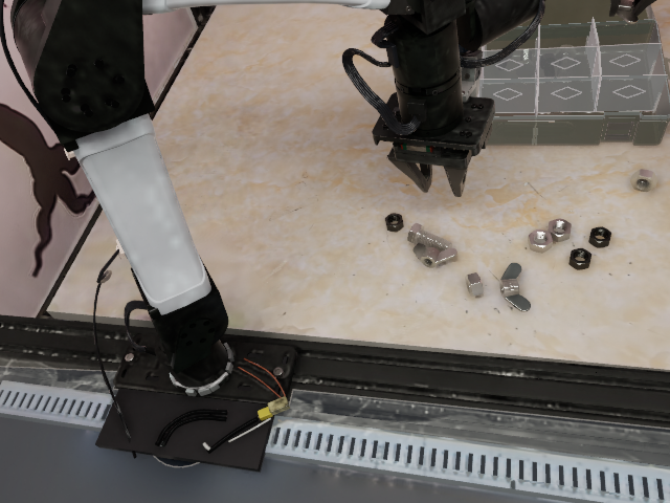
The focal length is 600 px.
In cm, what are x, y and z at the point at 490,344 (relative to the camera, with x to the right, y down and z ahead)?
(15.8, 9.4, 61.3)

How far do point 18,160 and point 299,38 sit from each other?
0.50 m

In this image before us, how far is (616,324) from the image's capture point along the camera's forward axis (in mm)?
601

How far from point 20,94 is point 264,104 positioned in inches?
13.41

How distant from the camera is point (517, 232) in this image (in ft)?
2.27

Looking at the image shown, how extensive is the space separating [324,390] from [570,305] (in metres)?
0.27

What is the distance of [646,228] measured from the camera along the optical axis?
663 millimetres

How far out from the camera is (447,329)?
63.2cm

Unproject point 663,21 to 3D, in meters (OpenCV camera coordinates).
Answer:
(0.474, -0.332, 0.873)

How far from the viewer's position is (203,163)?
2.861ft

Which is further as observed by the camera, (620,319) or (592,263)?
(592,263)

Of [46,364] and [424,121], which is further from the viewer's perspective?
[46,364]

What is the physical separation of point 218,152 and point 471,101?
0.43 meters

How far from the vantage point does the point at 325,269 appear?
2.332 feet

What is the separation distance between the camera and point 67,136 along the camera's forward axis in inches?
14.56

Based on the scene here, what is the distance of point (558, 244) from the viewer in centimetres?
67.1

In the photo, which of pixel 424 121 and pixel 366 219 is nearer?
pixel 424 121
